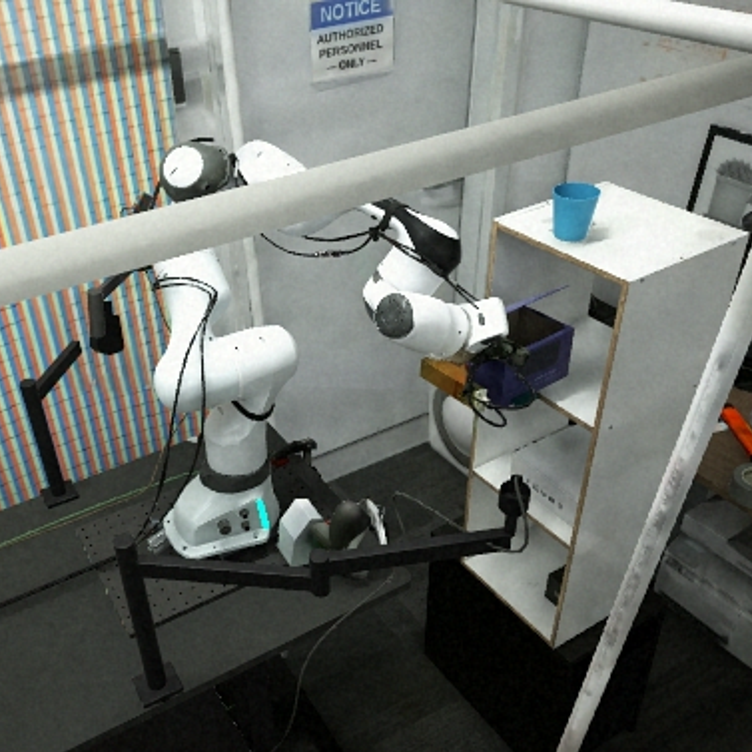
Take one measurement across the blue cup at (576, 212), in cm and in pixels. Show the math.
Real span: about 10.7 cm
Endpoints: (576, 182), (576, 241)
Span in pixels = 241 - 182 = 59 px
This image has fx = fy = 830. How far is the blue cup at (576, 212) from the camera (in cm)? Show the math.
Distance from the camera = focal length * real span / span in pixels = 830 * 10.7 / 59 = 150.5 cm
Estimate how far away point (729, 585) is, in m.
2.323
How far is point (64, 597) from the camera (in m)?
1.536
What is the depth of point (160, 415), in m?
2.529
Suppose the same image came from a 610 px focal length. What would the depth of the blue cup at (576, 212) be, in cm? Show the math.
Distance from the camera = focal length * real span / span in pixels = 610 * 10.7 / 59 = 110.6 cm
